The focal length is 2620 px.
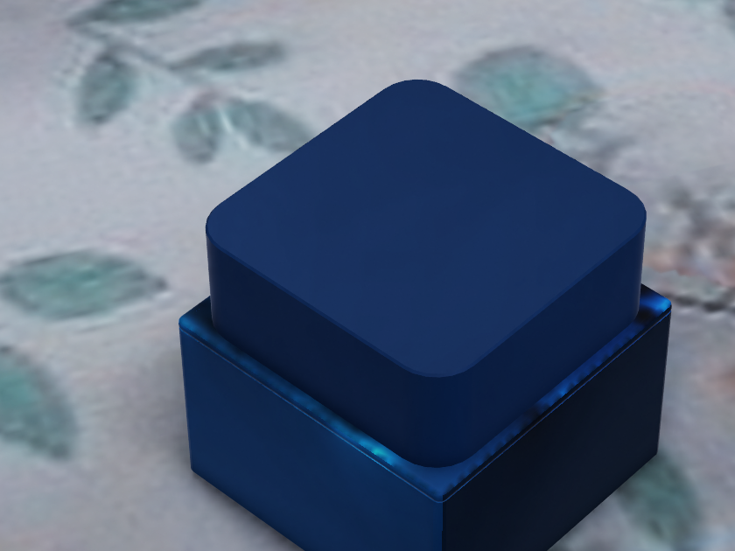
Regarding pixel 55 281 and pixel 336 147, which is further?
pixel 55 281

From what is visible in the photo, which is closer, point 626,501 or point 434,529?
point 434,529

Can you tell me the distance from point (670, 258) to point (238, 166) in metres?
0.093

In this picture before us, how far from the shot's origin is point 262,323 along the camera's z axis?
0.444 m

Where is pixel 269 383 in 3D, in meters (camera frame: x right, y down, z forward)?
(-0.017, 0.018, 0.448)

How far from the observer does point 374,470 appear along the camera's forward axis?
43.9cm

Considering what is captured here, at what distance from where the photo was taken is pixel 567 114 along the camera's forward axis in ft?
1.838

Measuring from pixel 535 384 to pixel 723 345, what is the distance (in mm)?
80

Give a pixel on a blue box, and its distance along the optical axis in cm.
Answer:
[476, 383], 42.4 cm

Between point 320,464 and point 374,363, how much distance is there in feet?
0.107

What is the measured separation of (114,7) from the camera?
58.9 cm

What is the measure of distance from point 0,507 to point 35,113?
4.43 inches

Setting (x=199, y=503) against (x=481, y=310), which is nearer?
(x=481, y=310)

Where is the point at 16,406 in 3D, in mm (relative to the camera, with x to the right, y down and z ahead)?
(-67, 25, 499)

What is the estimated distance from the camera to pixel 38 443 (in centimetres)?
49.2

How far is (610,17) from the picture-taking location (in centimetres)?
58.4

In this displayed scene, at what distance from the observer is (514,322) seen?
427mm

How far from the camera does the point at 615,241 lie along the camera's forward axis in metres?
0.441
